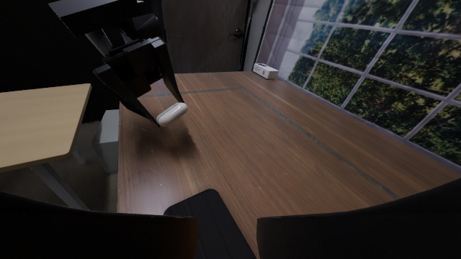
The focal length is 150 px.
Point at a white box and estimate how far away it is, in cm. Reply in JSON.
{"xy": [266, 72], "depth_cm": 80.8}
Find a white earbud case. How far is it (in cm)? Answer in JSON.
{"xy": [166, 118], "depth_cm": 26.8}
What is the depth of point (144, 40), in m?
0.25
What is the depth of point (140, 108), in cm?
26.4
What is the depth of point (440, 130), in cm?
41.3
